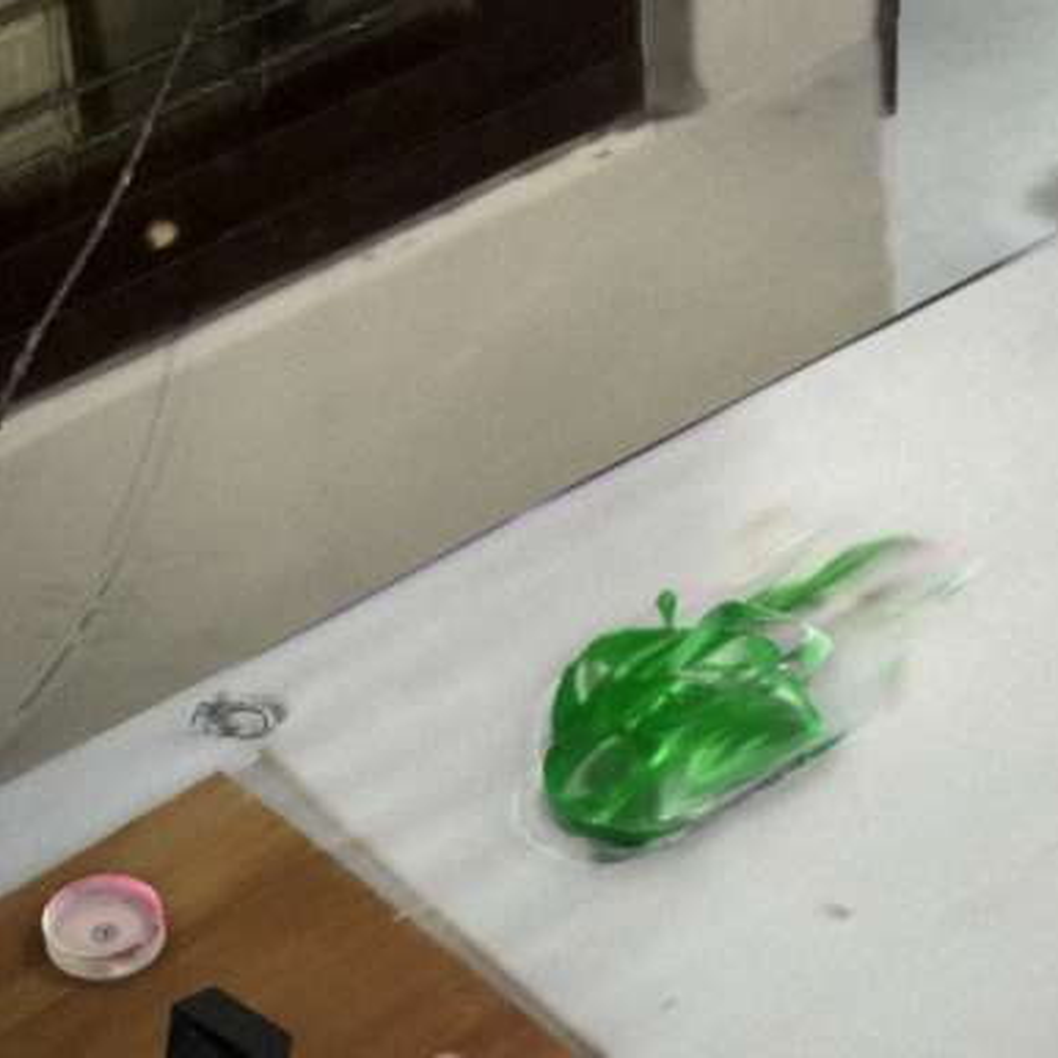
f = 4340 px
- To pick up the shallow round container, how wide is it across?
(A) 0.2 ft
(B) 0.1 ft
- (A)
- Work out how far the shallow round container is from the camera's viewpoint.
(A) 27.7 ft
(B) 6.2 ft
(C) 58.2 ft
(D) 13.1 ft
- (B)
